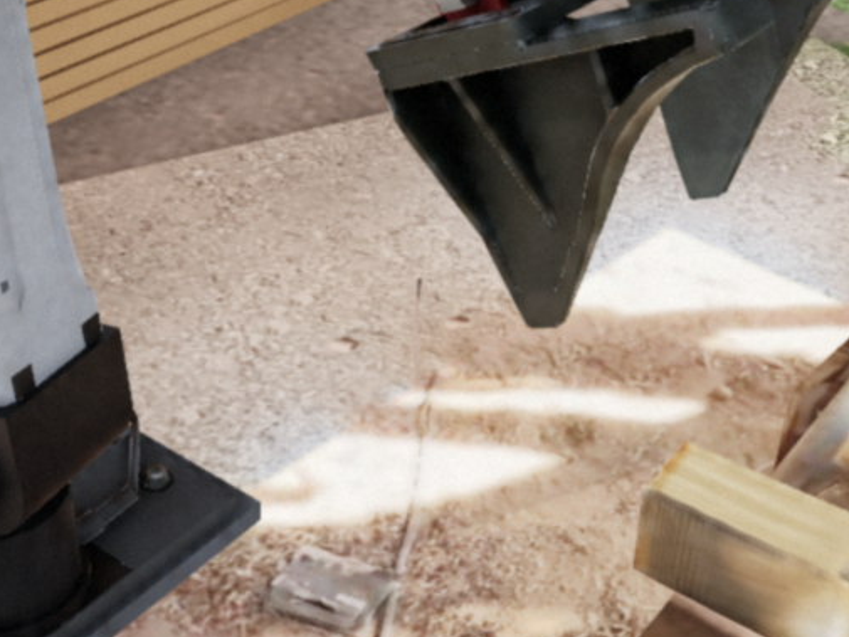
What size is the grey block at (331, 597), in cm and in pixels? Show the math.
True size: about 10.5 cm
Opposite edges: (279, 581), (364, 607)
Apparent size = sqrt((364 - 279)^2 + (607 - 581)^2) = 89 px
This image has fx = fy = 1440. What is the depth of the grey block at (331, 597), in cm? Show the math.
Depth = focal length * true size / apparent size = 1440 * 10.5 / 89 = 169.9 cm
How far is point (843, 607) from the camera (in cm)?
65.1
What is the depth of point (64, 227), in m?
0.551
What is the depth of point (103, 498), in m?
0.698
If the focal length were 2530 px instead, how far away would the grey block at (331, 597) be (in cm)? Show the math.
Depth = focal length * true size / apparent size = 2530 * 10.5 / 89 = 298.5 cm
